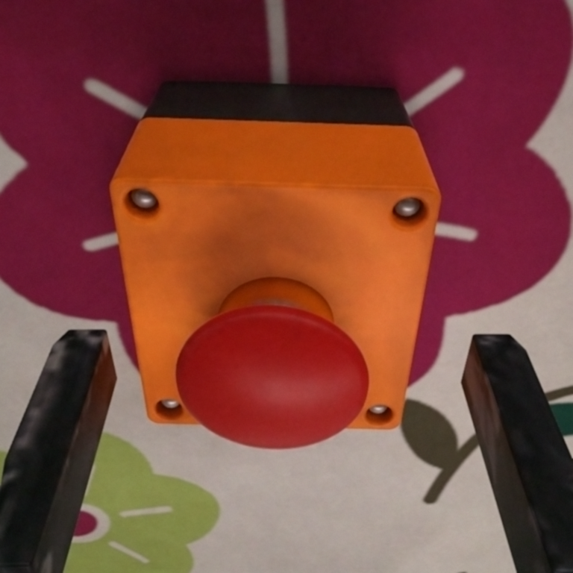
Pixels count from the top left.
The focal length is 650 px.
closer to camera: point column 480, row 371 or point column 83, row 13? Answer: point column 480, row 371
Let me know the depth of the orange button box at pixel column 260, row 321. Report lengths in cm. Answer: 13.0 cm
What's the depth to point column 276, row 53 in cm? Answer: 18.3 cm
nearer the camera? point column 506, row 257 or point column 323, row 542 Answer: point column 506, row 257
Say whether point column 195, row 433 is located less than 70 cm from the camera that shot this. Answer: yes
Is the gap between the camera and point column 13, row 288 smaller than 30 cm? Answer: yes
Give the 3D distance separating the orange button box at pixel column 260, row 321 and point column 13, row 288. Report lengths in cm. Answer: 13.2 cm
